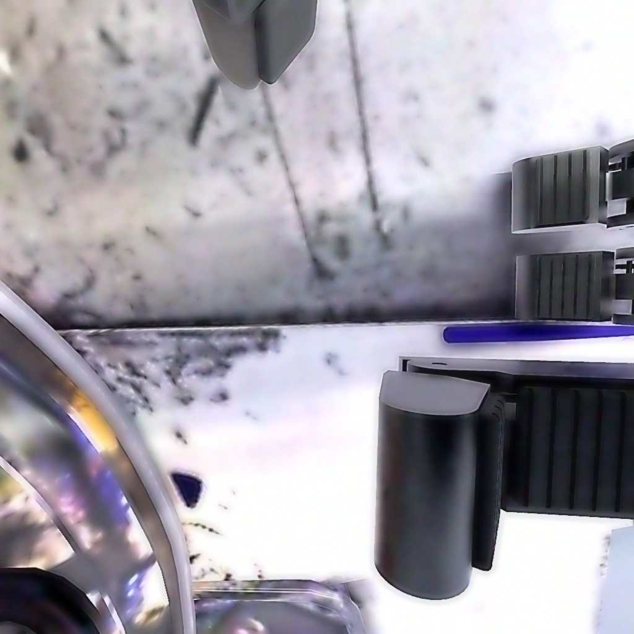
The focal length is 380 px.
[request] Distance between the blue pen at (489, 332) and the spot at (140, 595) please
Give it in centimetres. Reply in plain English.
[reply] A string stretched from the blue pen at (489, 332) to the spot at (140, 595) would measure 16.6 centimeters.
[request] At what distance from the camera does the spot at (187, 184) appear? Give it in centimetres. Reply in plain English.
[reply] As far as I can tell, the spot at (187, 184) is 13.5 centimeters from the camera.
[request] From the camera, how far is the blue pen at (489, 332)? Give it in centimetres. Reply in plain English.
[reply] The blue pen at (489, 332) lies at roughly 14.2 centimeters from the camera.
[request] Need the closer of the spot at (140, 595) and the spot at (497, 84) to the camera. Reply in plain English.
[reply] Of the spot at (140, 595) and the spot at (497, 84), nearest the camera position is the spot at (497, 84).
